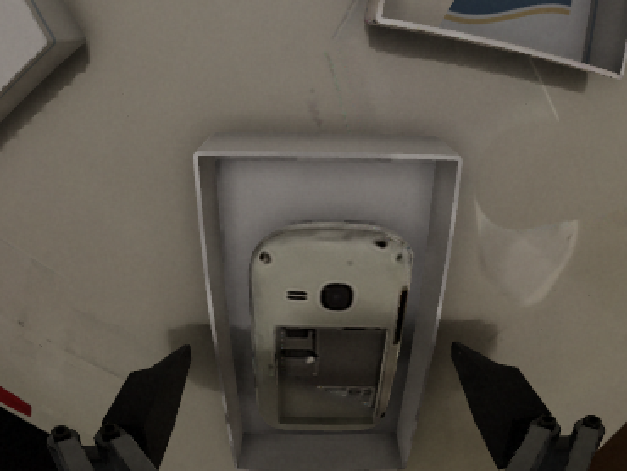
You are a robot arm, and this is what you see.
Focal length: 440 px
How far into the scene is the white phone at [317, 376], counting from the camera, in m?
I'd estimate 0.181 meters.
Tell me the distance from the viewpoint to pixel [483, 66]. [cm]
Estimated at 14.5 centimeters.
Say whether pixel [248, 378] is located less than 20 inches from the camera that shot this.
yes
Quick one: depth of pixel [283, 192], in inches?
It's 6.4 inches away.
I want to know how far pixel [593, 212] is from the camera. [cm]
Its depth is about 17.1 centimeters.
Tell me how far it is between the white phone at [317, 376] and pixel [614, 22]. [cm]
roughly 18.1 centimeters
